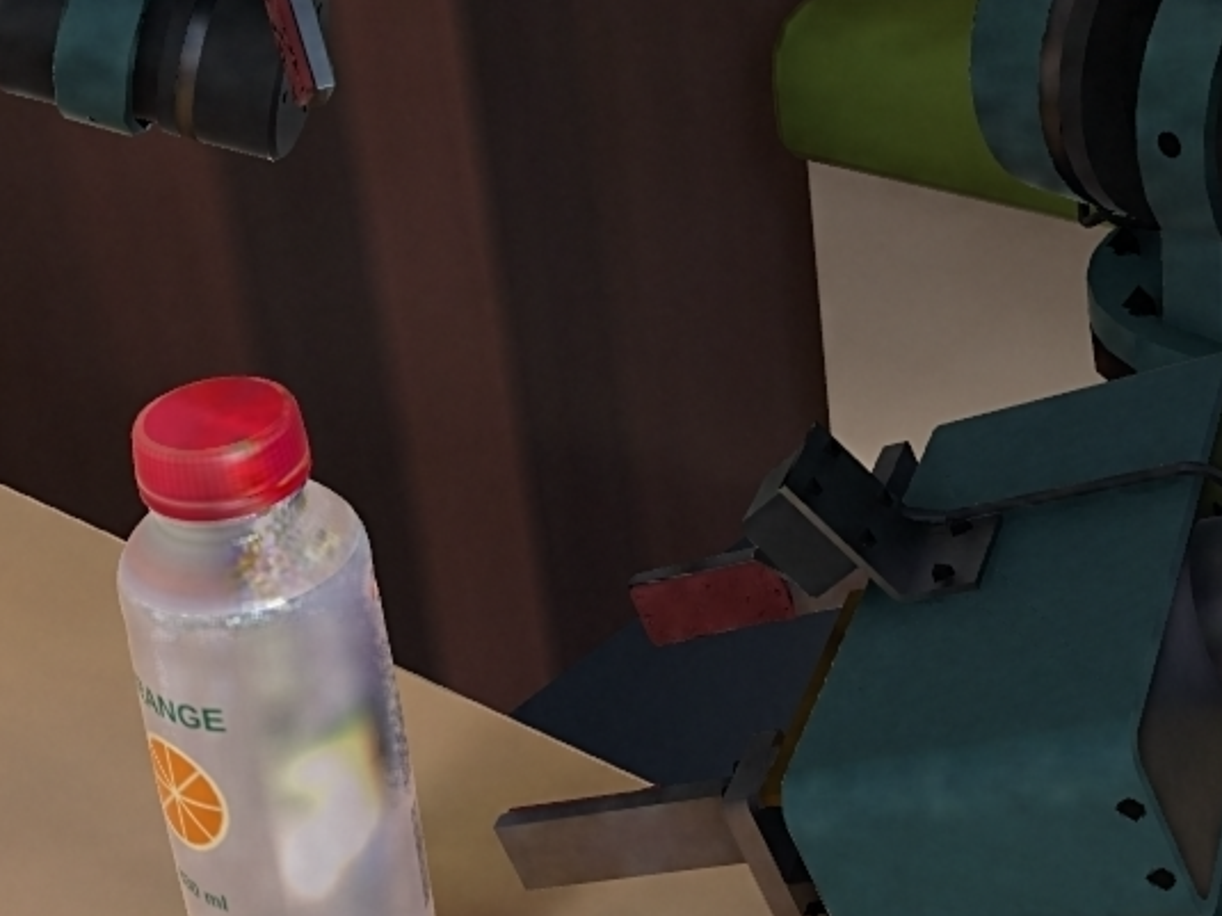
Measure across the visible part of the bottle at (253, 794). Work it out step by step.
True span ≈ 6.1 cm
Edges: (164, 812), (410, 763)
Apparent span = √((410 − 164)² + (812 − 763)²) = 251 px
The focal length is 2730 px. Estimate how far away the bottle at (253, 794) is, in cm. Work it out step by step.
Distance from the camera = focal length × true span / apparent span = 2730 × 6.1 / 251 = 66.3 cm
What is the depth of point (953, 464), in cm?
62.9
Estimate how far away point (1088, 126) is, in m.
0.79
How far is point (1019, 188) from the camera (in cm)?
197.8
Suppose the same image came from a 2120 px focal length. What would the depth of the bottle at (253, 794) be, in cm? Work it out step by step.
Distance from the camera = focal length × true span / apparent span = 2120 × 6.1 / 251 = 51.5 cm
